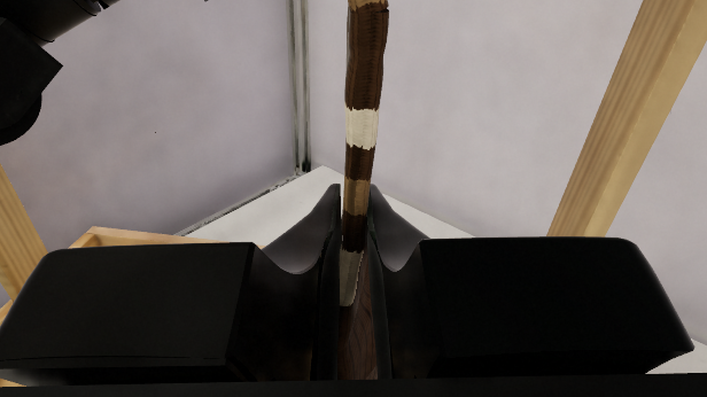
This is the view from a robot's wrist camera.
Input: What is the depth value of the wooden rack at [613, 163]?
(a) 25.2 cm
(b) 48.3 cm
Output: a
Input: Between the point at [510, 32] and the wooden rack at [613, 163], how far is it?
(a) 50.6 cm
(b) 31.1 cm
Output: b
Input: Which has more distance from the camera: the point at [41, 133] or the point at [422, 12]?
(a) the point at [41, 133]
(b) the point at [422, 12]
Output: b
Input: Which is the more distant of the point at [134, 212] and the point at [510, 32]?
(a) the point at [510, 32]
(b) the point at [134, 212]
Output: b
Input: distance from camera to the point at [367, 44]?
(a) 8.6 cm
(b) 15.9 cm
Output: a
